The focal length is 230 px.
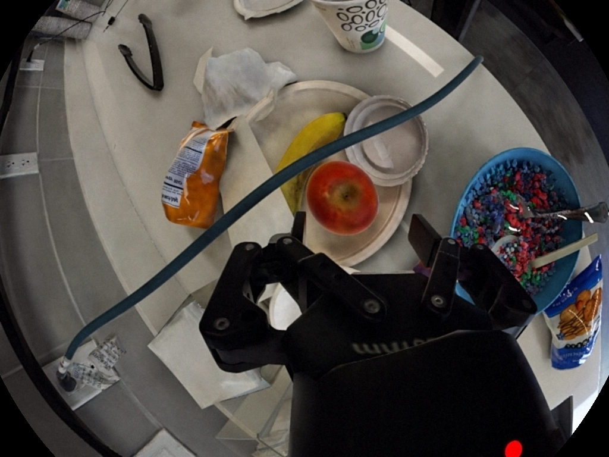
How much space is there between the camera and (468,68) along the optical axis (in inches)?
5.99

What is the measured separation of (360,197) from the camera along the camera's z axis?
0.646 ft

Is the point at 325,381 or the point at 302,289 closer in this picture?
the point at 325,381

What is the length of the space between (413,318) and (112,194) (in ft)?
1.833

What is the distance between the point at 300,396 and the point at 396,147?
228 mm

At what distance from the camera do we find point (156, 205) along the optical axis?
1.256 ft

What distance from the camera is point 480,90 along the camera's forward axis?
0.183 metres

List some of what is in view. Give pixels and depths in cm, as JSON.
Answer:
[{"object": "red apple", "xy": [332, 190], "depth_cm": 19.6}, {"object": "orange snack packet", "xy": [195, 167], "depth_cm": 25.2}, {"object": "crumpled white napkin", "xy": [243, 73], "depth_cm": 24.5}, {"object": "blue snack packet", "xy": [552, 311], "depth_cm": 16.3}]

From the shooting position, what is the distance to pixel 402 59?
208 mm

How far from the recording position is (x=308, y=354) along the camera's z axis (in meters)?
0.063

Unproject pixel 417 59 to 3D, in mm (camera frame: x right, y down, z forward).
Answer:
(134, -199, 201)

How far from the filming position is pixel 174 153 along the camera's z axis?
0.344 meters

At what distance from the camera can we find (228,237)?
333 mm

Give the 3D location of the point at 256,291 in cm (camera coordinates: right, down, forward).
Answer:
(-2.5, 3.3, 11.6)

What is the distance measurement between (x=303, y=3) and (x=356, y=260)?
1.202 feet

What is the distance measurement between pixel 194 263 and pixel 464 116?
450mm

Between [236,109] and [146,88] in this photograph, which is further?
[146,88]

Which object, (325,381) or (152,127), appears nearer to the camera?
(325,381)
